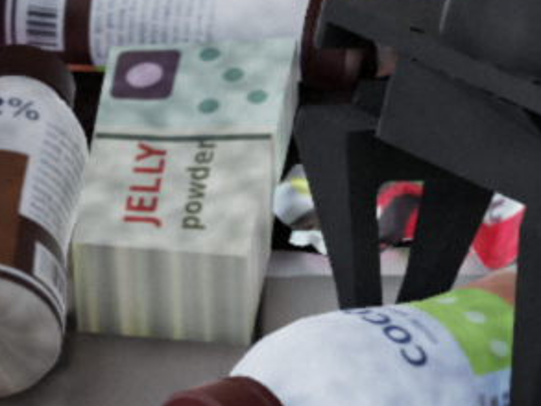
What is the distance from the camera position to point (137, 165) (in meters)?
1.351

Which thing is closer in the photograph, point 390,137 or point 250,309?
point 390,137

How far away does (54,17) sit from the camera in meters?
1.422

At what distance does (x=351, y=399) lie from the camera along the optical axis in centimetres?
93.4

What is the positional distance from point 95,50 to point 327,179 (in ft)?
1.503

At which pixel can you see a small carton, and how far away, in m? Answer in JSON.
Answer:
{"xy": [157, 120], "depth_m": 1.367}

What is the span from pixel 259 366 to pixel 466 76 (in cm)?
8.5

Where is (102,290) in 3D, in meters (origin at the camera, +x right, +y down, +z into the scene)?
(-0.057, 0.029, 1.338)

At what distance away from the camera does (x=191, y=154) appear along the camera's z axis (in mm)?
1355

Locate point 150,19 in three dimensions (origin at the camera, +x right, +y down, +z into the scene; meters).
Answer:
(-0.043, -0.065, 1.414)

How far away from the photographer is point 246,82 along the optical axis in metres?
1.382

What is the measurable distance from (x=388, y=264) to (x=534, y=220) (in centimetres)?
44.8

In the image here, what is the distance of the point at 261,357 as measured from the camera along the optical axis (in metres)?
0.946

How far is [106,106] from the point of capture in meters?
1.374

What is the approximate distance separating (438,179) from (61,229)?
1.175ft

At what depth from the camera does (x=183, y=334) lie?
4.419 feet
